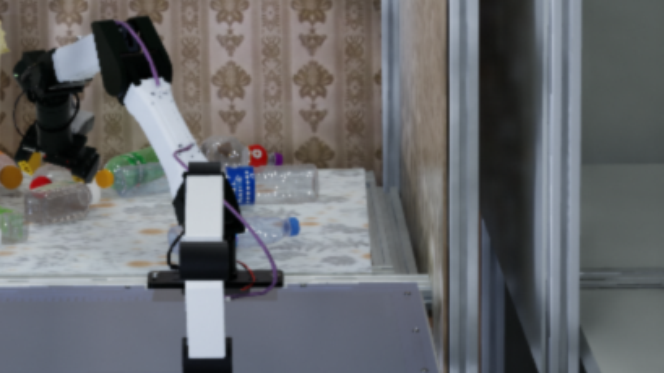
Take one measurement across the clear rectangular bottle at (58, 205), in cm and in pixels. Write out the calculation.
Physical size ≈ 6.4 cm
Edge pixels: (54, 183), (62, 221)
Size in the image = √((62 − 54)² + (221 − 183)²) = 39 px
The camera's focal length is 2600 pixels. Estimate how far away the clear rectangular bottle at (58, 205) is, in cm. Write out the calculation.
Depth = focal length × physical size ÷ size in the image = 2600 × 6.4 ÷ 39 = 426.7 cm
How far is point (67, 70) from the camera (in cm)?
412.3
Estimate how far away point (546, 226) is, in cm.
352.6
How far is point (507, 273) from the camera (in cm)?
403.8
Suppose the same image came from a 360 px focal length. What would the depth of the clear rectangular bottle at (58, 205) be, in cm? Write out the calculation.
Depth = focal length × physical size ÷ size in the image = 360 × 6.4 ÷ 39 = 59.1 cm
